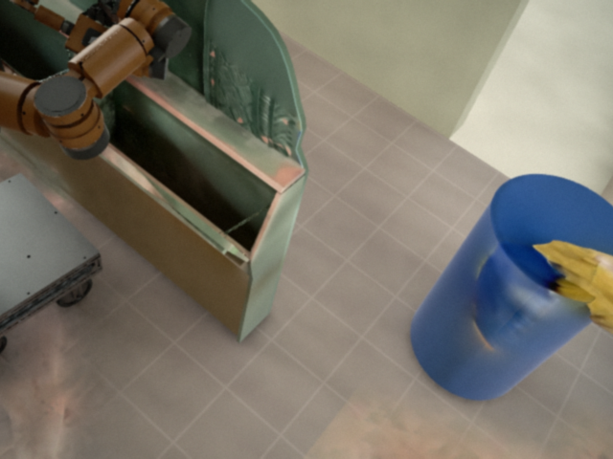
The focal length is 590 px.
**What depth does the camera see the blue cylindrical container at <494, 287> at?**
210 cm.

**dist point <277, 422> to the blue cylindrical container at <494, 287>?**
105 cm.

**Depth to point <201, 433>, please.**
237 cm.

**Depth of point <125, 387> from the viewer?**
242 cm.

